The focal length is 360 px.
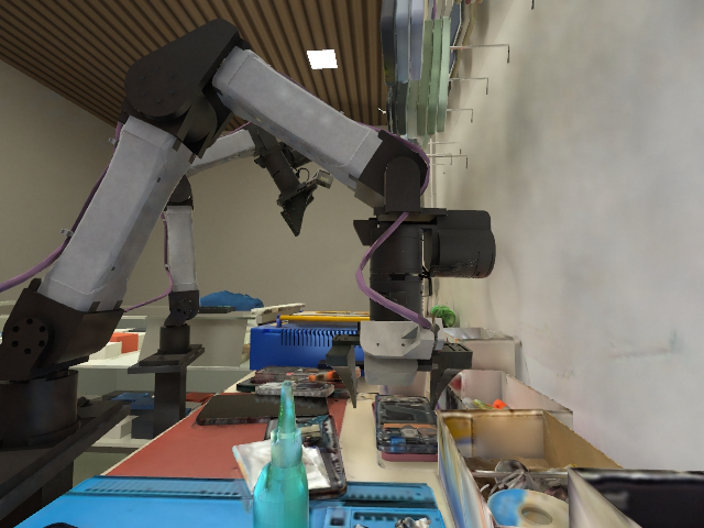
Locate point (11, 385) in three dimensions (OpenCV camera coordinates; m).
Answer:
(-0.318, 0.114, 0.332)

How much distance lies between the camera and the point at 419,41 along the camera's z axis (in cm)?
30.4

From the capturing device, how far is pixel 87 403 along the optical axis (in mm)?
444

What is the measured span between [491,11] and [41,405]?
2.825 ft

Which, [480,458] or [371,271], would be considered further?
[371,271]

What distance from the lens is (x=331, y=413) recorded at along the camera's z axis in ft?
1.556

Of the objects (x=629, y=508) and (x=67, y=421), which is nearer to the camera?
(x=629, y=508)

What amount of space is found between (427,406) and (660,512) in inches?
12.68

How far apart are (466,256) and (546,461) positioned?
0.195m

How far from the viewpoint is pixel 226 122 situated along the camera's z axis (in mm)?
429

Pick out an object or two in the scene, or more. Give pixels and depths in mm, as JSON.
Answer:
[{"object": "open phone", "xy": [394, 424], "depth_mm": 400}, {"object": "teal squeeze bottle", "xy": [286, 488], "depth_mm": 219}]

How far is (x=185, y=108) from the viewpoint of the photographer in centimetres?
34.9

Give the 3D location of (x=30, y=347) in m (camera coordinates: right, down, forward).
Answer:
(-0.295, 0.076, 0.326)

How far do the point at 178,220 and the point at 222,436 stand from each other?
21.97 inches

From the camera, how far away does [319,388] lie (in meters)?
0.497

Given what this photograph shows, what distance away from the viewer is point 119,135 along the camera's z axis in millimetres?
370

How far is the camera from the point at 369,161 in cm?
35.9

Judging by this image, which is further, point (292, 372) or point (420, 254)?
point (292, 372)
